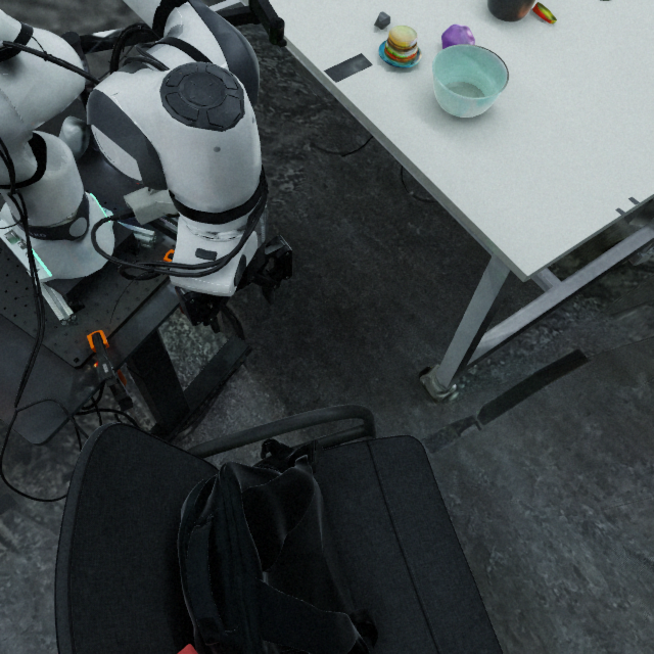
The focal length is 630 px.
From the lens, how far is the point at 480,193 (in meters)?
1.265

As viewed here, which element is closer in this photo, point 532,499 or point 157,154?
point 157,154

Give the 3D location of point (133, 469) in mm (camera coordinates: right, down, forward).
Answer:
(-279, 205, 912)

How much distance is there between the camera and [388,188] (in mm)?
2285

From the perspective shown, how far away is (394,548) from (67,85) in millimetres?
993

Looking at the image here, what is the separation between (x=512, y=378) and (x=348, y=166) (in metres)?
0.975

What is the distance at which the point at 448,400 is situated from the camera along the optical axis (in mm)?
1904

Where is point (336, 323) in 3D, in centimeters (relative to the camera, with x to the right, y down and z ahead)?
(3.1, -1.1, 201.4)

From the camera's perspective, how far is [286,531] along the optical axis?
99.1 cm

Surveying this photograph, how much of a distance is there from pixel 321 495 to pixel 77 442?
0.876 m

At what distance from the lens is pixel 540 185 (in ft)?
4.203

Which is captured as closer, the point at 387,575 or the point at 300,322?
the point at 387,575

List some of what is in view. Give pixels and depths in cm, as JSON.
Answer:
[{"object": "green bowl", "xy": [478, 76], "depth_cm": 139.1}, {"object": "black backpack", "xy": [275, 547], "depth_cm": 92.9}]

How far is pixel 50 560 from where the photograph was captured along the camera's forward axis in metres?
1.649

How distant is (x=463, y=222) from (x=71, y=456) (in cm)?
125.7

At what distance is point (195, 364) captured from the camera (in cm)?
192.9

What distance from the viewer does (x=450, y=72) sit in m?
1.390

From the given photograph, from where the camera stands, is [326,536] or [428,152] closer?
[326,536]
